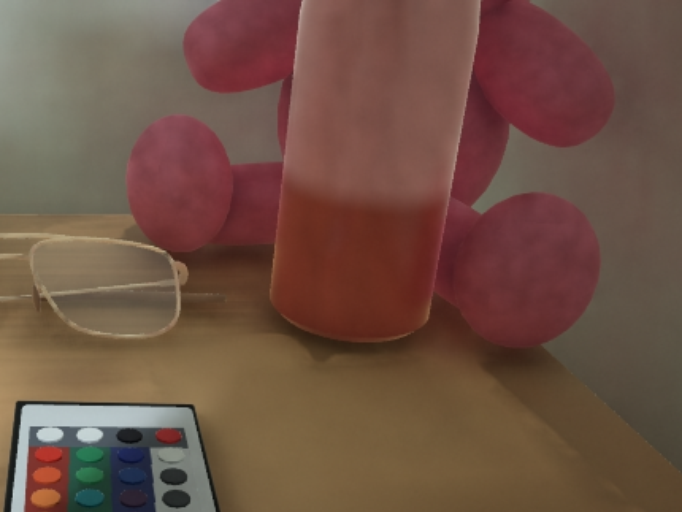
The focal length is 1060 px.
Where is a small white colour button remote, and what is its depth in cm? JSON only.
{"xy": [72, 504], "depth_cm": 27.1}
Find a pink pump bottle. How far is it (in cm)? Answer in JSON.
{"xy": [348, 91], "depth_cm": 35.1}
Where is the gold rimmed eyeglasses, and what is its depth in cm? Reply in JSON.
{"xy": [121, 282], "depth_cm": 39.2}
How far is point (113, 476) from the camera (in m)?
0.284
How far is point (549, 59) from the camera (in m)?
0.406
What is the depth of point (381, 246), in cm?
37.0
